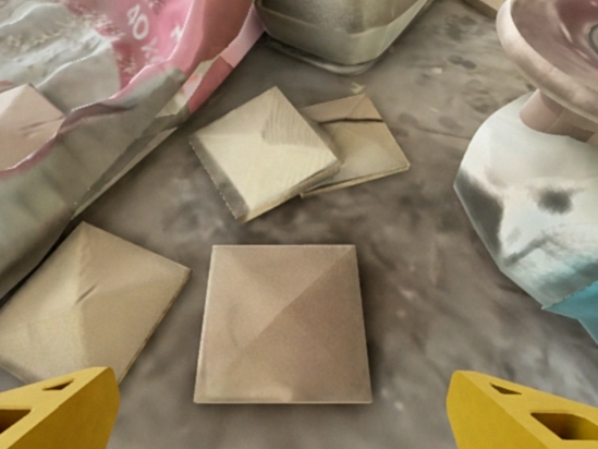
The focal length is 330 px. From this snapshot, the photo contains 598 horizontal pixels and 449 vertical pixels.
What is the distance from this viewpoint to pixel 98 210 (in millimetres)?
181

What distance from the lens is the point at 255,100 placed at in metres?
0.208

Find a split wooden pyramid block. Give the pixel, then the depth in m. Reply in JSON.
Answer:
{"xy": [345, 136], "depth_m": 0.199}

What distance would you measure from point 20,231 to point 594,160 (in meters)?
0.236

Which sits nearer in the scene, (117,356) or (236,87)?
(117,356)

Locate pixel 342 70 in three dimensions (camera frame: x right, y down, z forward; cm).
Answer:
(3.2, -11.4, 25.3)

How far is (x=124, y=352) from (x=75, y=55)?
238mm

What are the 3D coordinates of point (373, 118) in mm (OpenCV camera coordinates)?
(47, -67, 216)

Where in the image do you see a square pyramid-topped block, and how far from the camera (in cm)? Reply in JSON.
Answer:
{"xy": [297, 330], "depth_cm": 13.8}

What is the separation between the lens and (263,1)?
23.6 centimetres

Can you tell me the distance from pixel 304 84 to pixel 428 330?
18.2cm

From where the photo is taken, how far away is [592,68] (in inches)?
3.95

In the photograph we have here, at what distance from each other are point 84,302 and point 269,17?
0.223 m

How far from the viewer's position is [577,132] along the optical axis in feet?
0.399

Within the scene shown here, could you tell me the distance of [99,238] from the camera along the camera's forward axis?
0.167 m

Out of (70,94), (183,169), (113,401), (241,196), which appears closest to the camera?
(113,401)

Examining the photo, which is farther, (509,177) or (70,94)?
(70,94)

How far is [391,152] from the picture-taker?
20.0 cm

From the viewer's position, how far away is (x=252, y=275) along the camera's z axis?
153 millimetres
